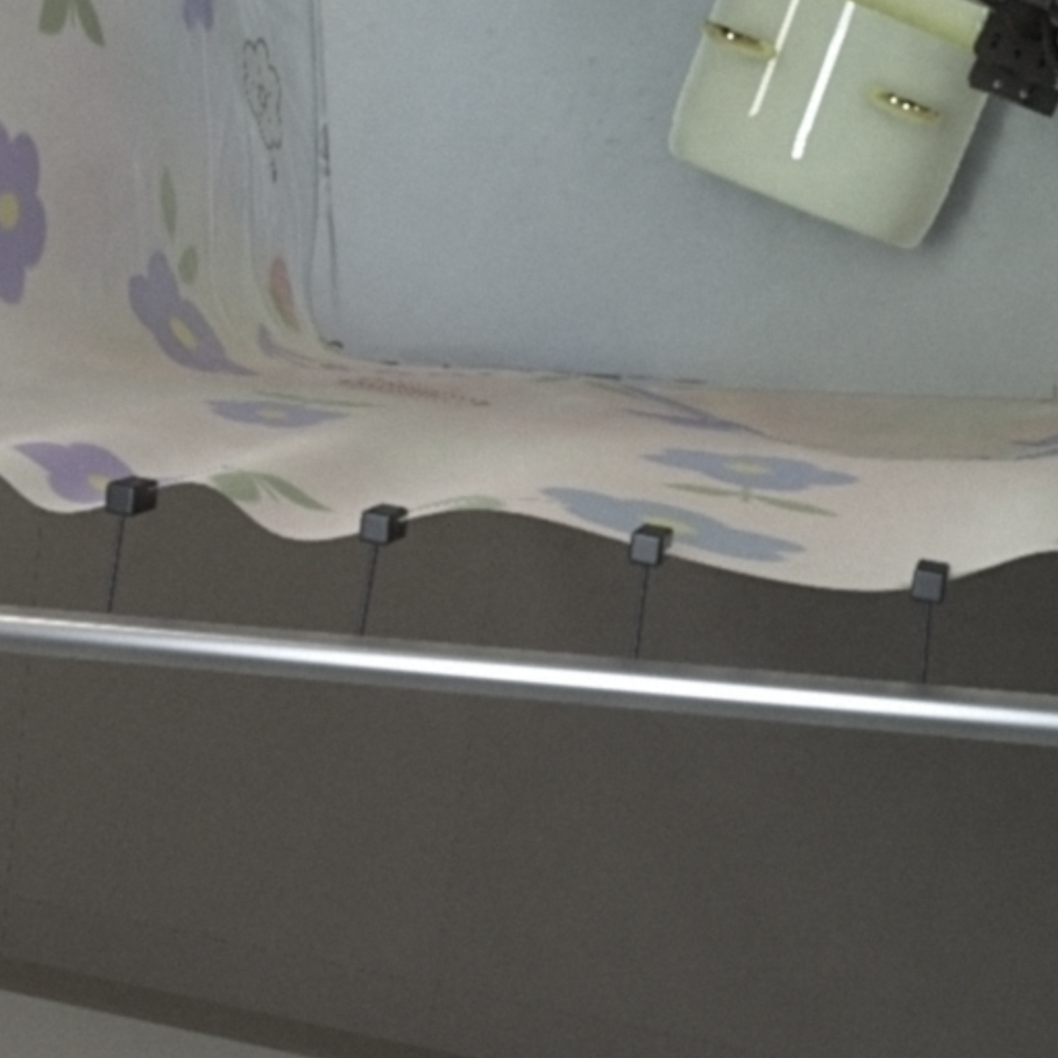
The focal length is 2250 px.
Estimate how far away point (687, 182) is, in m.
1.94
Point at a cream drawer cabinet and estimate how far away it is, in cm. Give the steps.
Pixel: (873, 131)
Opposite edges: (710, 18), (973, 131)
Apparent size = √((973 - 710)² + (131 - 18)²) = 286 px
True size ≈ 22.1 cm
Depth = focal length × true size / apparent size = 2250 × 22.1 / 286 = 173.9 cm
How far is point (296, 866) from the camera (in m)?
2.93
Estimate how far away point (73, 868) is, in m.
2.99
